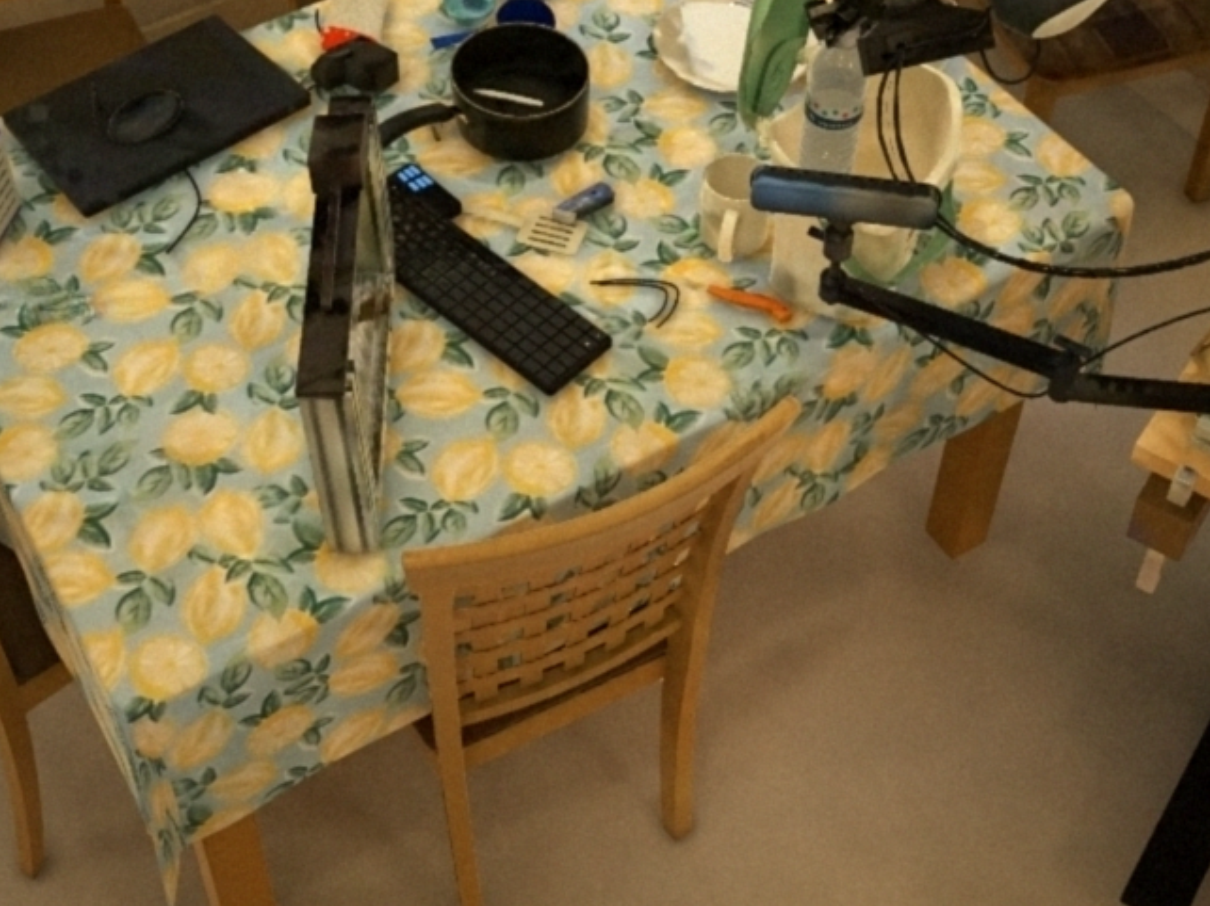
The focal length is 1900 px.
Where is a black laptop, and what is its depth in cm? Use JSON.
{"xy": [61, 138], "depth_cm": 243.6}
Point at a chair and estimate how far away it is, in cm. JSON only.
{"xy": [470, 724], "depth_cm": 221.0}
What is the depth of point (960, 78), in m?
2.544
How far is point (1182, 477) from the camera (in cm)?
196.6
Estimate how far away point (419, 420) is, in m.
2.131
